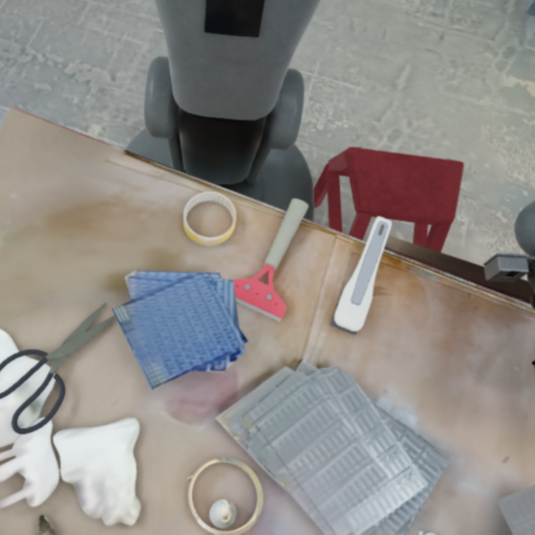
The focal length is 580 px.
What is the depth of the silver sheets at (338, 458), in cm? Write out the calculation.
Real size ≈ 12.0 cm
Opposite edges: (302, 487), (370, 433)
Size in pixels = √((370 - 302)² + (487 - 433)²) = 87 px
Depth = focal length × real size / size in pixels = 580 × 12.0 / 87 = 80.0 cm
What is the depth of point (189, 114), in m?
0.969
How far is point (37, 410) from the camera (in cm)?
81.6
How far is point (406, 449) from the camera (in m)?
0.795
